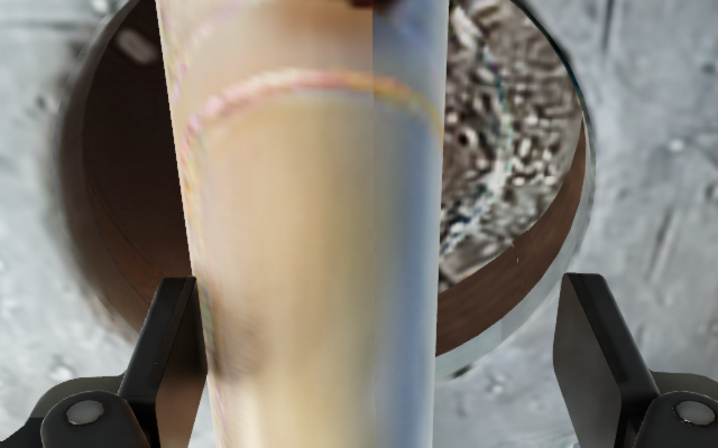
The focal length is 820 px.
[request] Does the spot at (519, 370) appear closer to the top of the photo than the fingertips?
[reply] no
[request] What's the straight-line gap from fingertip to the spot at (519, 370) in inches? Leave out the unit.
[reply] 2.2
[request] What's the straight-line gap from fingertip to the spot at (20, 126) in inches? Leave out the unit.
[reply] 3.2
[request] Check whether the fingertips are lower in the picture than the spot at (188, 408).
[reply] no
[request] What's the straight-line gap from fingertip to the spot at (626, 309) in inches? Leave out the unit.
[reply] 2.6
